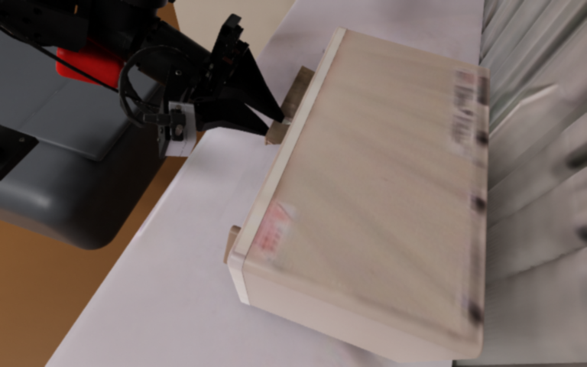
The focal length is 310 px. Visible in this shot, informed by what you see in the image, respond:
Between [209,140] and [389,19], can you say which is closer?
[209,140]

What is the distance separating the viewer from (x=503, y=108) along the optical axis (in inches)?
22.11

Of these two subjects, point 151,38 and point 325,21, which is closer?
point 151,38

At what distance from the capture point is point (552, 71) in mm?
437

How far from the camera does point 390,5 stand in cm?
84.4

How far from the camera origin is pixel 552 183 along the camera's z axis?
36.5 cm

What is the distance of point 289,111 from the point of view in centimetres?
37.0

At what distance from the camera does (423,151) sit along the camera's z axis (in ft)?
1.086

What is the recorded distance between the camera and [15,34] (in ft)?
0.824

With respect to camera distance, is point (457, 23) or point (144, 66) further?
point (457, 23)

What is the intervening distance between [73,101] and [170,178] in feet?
2.410

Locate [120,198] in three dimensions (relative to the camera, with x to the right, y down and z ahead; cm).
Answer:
(-37.9, 3.3, 69.0)

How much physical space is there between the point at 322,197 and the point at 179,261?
0.271 meters

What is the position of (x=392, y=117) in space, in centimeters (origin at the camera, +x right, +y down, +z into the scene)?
(11.1, -7.4, 35.3)

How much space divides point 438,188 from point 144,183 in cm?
67.8

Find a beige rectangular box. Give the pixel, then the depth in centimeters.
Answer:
(373, 204), 29.4 centimeters

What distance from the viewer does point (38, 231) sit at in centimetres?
66.1

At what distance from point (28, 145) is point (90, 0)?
0.893 ft
